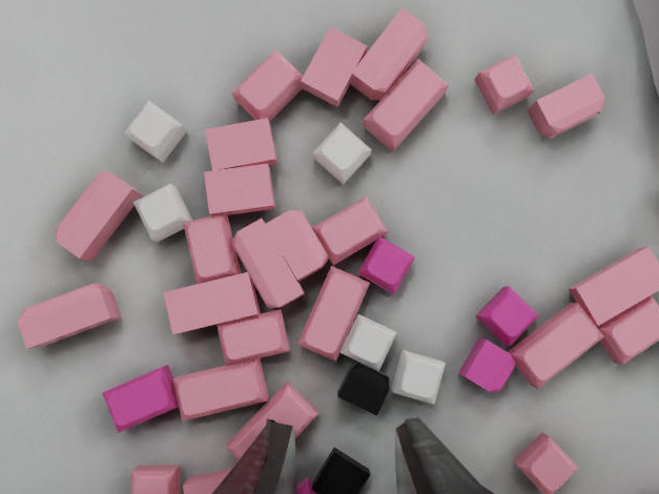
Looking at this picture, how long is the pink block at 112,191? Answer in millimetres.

Roughly 17 mm.

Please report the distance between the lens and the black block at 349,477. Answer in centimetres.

Roughly 15.0 cm.

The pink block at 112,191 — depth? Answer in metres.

Roughly 0.153 m.

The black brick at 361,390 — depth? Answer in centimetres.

Roughly 15.1 cm.

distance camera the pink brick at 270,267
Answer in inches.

Roughly 6.0 in.

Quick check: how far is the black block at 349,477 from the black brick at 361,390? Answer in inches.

Roughly 0.6 in.

